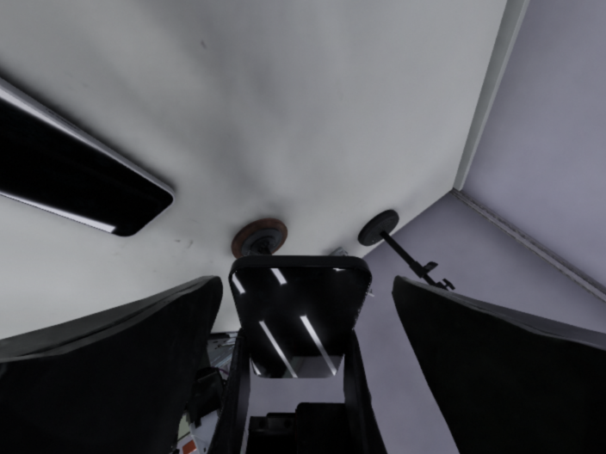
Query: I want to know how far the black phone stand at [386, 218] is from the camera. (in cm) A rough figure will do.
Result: Approximately 50 cm.
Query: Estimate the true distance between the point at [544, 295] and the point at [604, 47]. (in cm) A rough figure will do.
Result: Straight line: 48 cm.
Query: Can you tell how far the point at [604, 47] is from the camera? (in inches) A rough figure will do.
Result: Somewhere near 10 in.
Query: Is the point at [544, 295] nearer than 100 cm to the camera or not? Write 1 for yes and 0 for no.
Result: 1
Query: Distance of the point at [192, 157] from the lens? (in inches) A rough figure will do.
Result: Depth: 8 in.
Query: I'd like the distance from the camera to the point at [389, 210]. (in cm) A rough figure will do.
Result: Close to 51 cm.
